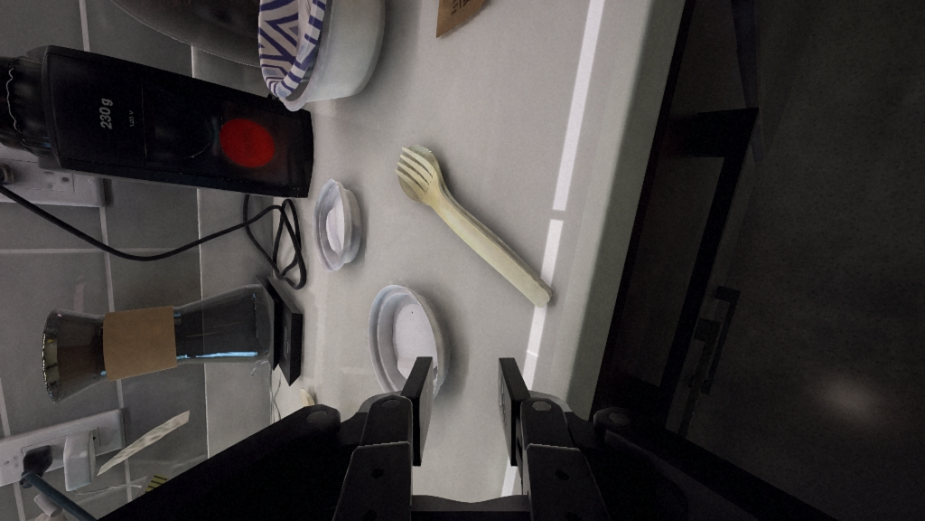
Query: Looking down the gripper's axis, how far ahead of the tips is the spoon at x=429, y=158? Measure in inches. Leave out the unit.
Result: 3.3
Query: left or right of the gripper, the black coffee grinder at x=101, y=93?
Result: left
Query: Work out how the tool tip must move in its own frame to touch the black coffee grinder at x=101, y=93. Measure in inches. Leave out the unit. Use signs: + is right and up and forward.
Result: -12.7, 7.6, 5.8
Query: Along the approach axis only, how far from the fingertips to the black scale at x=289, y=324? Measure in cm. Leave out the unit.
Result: 29.8
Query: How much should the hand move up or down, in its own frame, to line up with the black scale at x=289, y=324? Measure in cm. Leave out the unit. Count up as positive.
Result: -5.4
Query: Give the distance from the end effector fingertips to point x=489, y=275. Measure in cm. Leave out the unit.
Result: 6.7
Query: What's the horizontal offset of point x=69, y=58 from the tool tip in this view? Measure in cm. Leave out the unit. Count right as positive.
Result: -34.8
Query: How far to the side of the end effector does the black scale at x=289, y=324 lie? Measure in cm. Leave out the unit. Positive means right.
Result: -25.1
